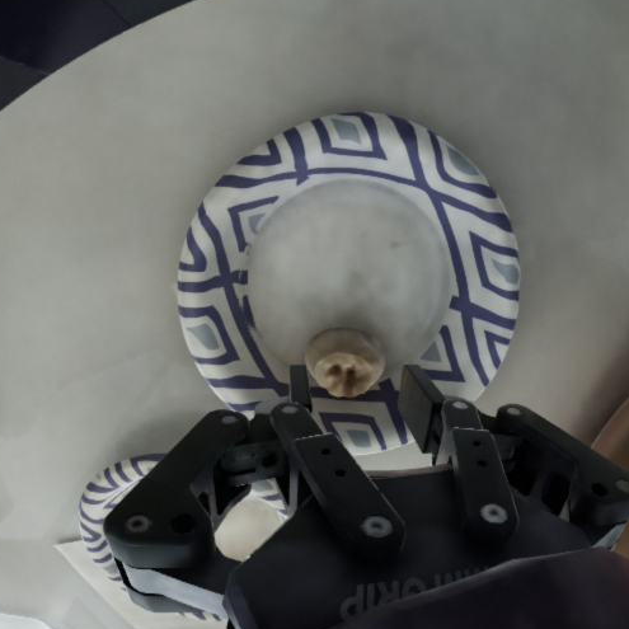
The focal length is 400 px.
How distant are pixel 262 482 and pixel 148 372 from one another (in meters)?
0.085

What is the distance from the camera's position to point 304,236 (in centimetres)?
18.6

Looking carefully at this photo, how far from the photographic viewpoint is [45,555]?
0.241 meters

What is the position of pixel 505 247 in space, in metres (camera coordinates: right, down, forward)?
(0.081, -0.030, 0.157)

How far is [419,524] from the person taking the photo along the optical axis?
0.075m

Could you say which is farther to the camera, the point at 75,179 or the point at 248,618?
the point at 75,179

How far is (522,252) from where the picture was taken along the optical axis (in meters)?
0.196

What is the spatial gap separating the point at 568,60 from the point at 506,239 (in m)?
0.133

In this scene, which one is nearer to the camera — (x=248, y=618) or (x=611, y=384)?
(x=248, y=618)

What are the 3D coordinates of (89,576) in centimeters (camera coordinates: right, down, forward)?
(-18.7, 21.7, 24.5)

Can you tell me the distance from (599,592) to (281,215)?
17.7 centimetres

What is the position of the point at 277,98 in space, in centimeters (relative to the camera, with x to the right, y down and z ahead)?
(-1.6, -10.2, 16.9)

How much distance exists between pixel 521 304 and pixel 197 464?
0.621 ft

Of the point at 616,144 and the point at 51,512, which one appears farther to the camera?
the point at 51,512

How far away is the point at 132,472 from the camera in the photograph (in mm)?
176

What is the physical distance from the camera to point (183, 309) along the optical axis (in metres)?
0.156

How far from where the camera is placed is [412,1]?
15.7 centimetres

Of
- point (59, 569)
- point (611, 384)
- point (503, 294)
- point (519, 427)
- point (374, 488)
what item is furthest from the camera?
point (59, 569)

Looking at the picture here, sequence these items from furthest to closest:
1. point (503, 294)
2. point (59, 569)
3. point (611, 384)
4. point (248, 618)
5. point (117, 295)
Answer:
point (59, 569) > point (611, 384) > point (117, 295) > point (503, 294) > point (248, 618)

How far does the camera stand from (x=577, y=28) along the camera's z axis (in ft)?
0.525

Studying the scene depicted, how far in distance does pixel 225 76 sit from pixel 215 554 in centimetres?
19.0

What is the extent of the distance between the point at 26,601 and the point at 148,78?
0.487 metres

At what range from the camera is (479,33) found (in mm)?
163
